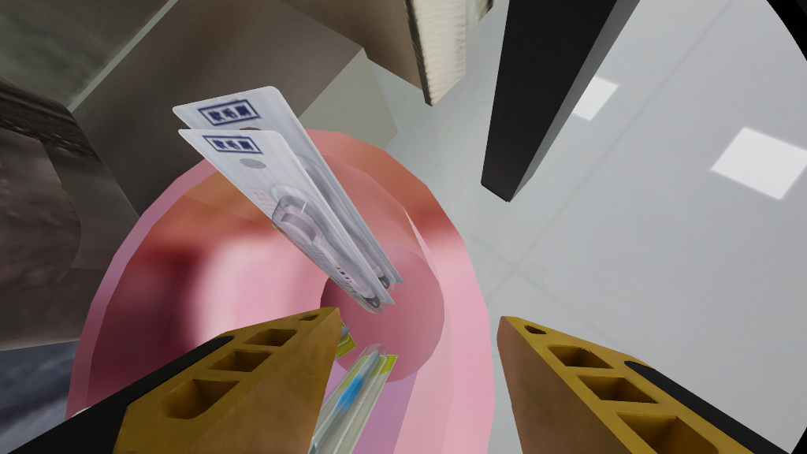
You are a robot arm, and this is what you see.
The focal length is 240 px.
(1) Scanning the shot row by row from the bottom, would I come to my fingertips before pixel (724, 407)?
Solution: No.
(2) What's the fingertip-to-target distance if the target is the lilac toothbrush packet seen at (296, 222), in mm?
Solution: The lilac toothbrush packet seen at (296, 222) is 78 millimetres away.
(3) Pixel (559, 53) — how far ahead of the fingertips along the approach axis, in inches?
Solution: Pixel (559, 53) is 2.7 inches ahead.
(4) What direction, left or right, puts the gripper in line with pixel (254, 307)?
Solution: Confirmed: left.
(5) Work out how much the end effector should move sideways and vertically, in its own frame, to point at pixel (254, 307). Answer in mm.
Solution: The sideways and vertical offset from the gripper's axis to pixel (254, 307) is 148 millimetres to the left and 85 millimetres down.
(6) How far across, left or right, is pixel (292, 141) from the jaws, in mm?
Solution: Around 63 millimetres to the left.
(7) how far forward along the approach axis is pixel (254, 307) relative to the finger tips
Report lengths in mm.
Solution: Pixel (254, 307) is 89 millimetres ahead.
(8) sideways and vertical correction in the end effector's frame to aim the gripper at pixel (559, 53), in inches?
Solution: The sideways and vertical offset from the gripper's axis to pixel (559, 53) is 2.5 inches to the right and 4.0 inches up.
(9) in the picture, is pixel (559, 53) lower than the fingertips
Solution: No.
